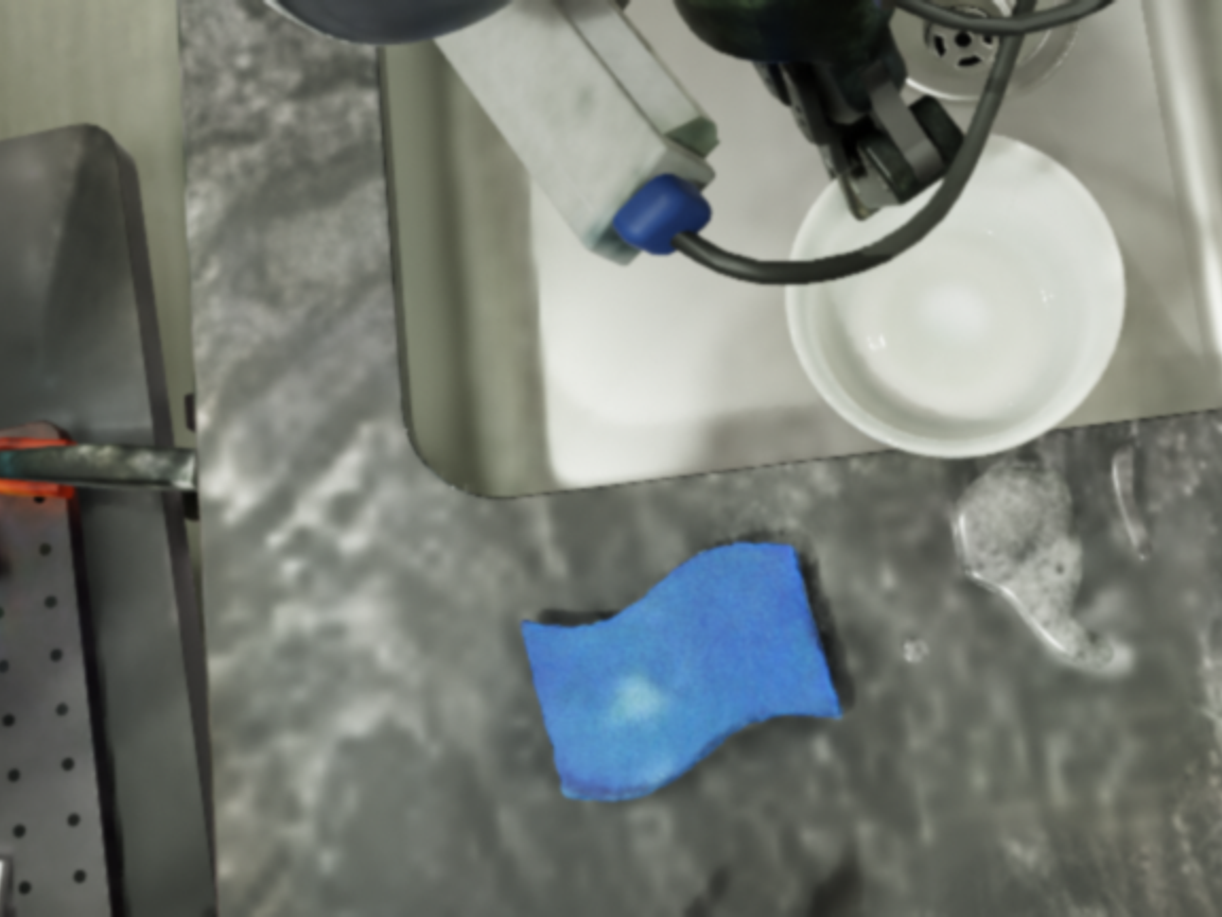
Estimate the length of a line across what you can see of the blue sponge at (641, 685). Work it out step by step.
Physical size ~ 10.9 cm
Edge pixels: (545, 722), (814, 619)
Apparent size = sqrt((814 - 545)**2 + (722 - 619)**2) = 288 px
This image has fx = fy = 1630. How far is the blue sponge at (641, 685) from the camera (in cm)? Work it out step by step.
Distance from the camera = focal length * physical size / apparent size = 1630 * 10.9 / 288 = 61.7 cm
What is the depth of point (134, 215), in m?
0.83
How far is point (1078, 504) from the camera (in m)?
0.64
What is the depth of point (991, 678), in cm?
63.1
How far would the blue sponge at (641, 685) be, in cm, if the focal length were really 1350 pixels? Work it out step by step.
Distance from the camera = focal length * physical size / apparent size = 1350 * 10.9 / 288 = 51.1 cm
